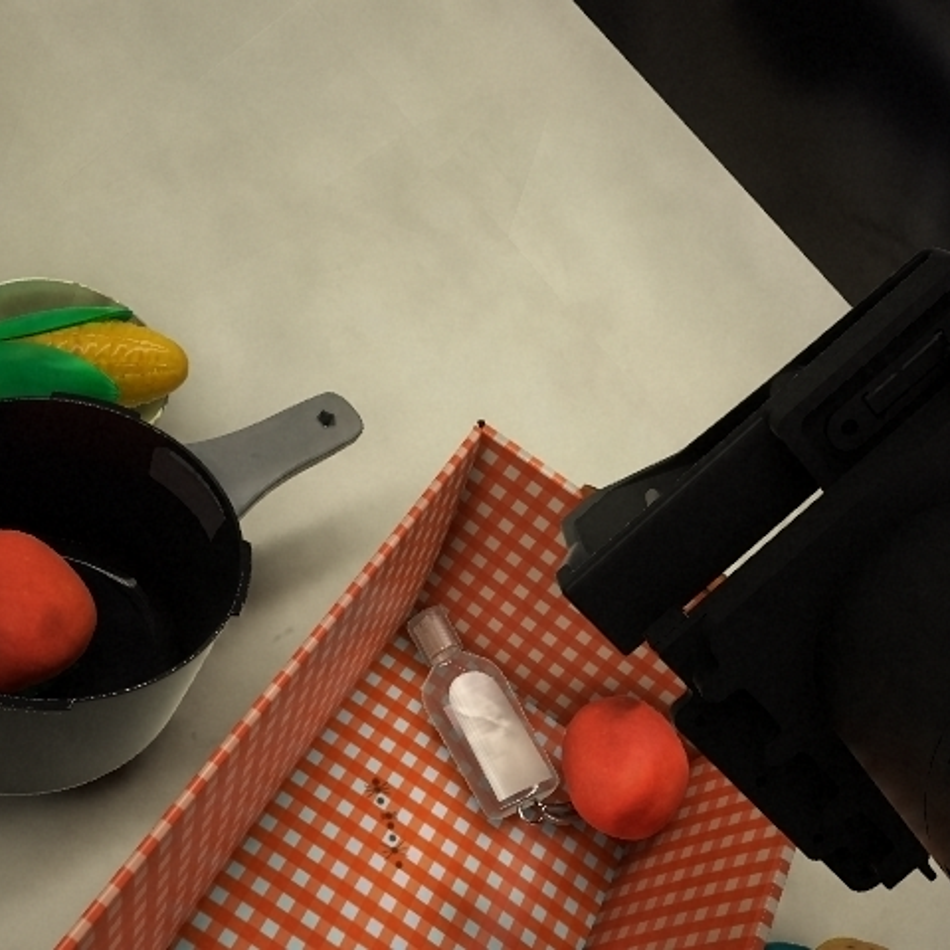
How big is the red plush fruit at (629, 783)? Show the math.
Physical span ≈ 5.8 cm
Endpoints: (607, 696), (643, 838)
Apparent span = √((643 - 607)² + (838 - 696)²) = 146 px
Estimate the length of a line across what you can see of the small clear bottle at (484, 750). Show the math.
Physical span ≈ 3.3 cm
Endpoints: (457, 765), (530, 725)
Apparent span = √((530 - 457)² + (765 - 725)²) = 83 px
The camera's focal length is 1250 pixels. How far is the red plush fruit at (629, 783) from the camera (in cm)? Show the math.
Distance from the camera = focal length × physical span / apparent span = 1250 × 5.8 / 146 = 49.7 cm
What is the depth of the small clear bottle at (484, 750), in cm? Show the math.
Distance from the camera = focal length × physical span / apparent span = 1250 × 3.3 / 83 = 49.7 cm
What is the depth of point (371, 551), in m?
0.55
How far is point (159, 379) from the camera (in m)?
0.49
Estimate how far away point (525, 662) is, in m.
0.52
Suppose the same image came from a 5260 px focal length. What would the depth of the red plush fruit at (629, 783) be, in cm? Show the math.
Distance from the camera = focal length × physical span / apparent span = 5260 × 5.8 / 146 = 209.0 cm
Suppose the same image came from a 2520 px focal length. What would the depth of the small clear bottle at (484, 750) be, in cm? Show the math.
Distance from the camera = focal length × physical span / apparent span = 2520 × 3.3 / 83 = 100.2 cm
